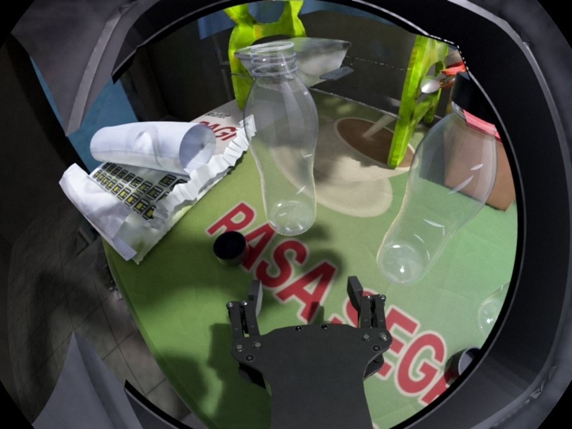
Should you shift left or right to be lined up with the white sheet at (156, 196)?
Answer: left
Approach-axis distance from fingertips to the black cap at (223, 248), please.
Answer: ~9.6 cm
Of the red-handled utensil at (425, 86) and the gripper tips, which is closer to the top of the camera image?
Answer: the red-handled utensil at (425, 86)
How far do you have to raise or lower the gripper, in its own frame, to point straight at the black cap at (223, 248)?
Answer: down 1.6 cm
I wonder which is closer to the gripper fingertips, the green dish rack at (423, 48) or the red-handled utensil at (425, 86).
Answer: the red-handled utensil
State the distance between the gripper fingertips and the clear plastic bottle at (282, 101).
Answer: ~14.5 cm
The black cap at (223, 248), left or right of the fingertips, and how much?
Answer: left 9.3 cm
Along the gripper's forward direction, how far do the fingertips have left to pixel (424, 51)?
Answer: ~11.3 cm
